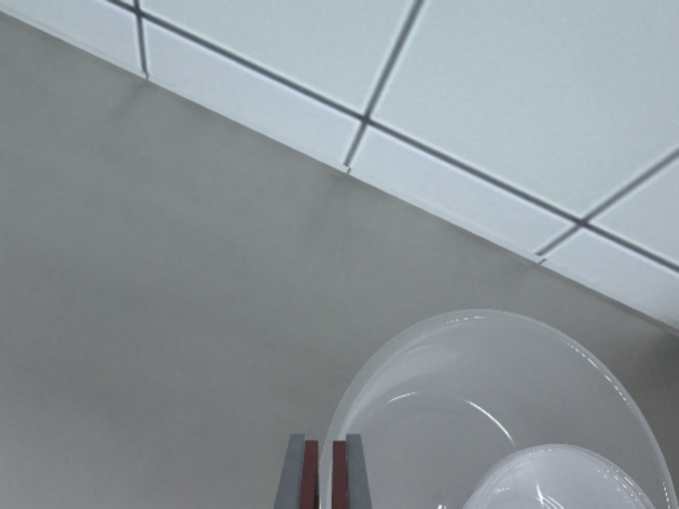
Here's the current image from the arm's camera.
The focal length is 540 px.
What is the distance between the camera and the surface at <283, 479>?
around 11.0 centimeters
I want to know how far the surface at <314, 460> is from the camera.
around 11.7 centimeters
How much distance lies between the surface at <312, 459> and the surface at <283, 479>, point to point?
around 0.9 centimeters
